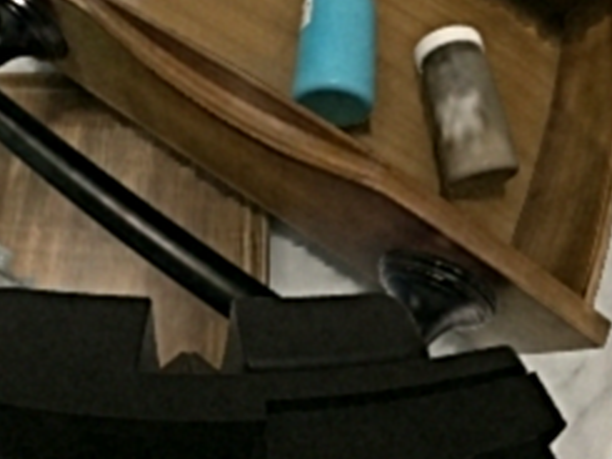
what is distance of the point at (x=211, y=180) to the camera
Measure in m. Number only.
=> 0.259
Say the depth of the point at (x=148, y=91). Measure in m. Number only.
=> 0.187
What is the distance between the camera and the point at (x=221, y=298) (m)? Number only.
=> 0.170
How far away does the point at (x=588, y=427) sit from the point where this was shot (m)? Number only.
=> 0.290
